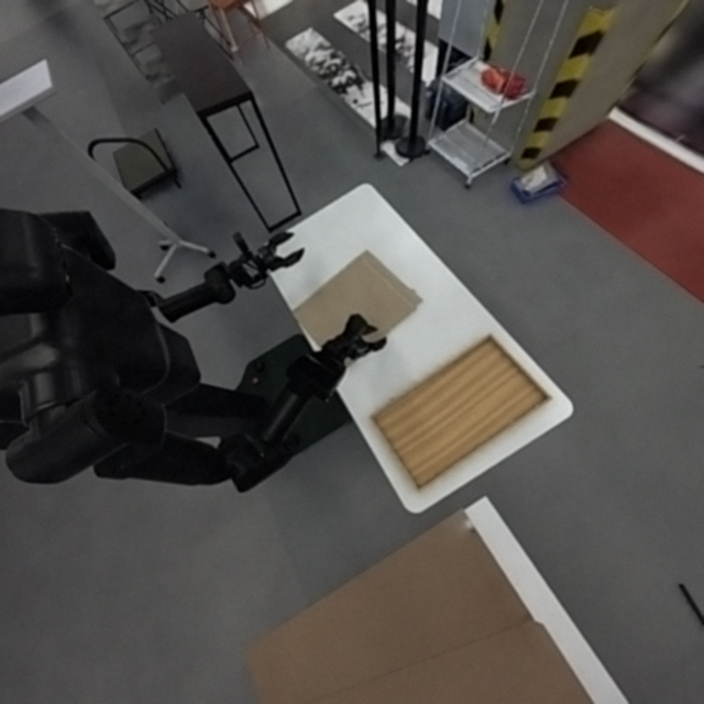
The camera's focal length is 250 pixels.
Input: Is the wooden tray seen at (476, 403) or the container seen at (536, 188) the nearer one?
[A] the wooden tray
[B] the container
Output: [A] the wooden tray
Input: Please tell me the depth of the rack seen at (484, 94) as seen from the camera.
[A] 0.8 metres
[B] 1.6 metres
Output: [B] 1.6 metres
Input: Whats the length of the wooden tray seen at (476, 403)
[A] 2.1 metres
[B] 0.5 metres
[C] 1.0 metres
Output: [B] 0.5 metres
